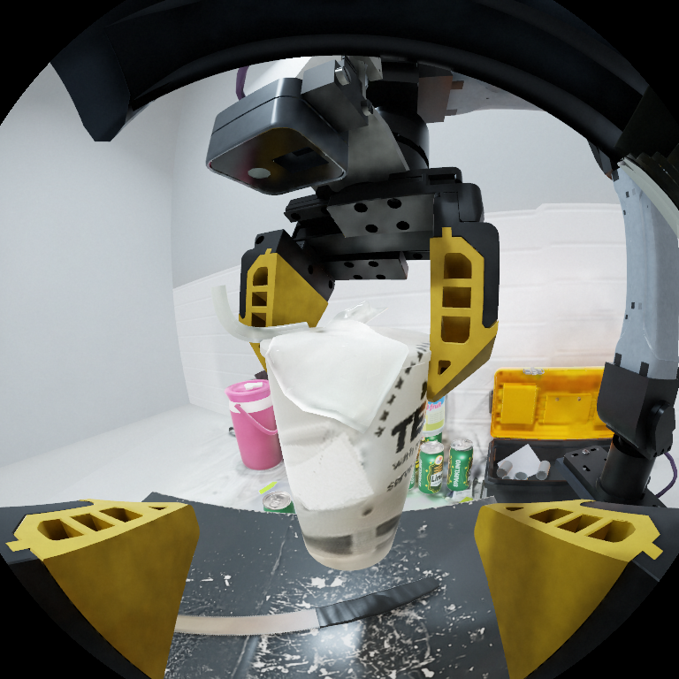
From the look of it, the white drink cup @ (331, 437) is 9.6 cm from the camera.
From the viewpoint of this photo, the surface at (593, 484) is 18.6 cm away.
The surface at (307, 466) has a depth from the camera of 10.4 cm.
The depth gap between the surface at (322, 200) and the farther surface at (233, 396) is 54.5 cm.
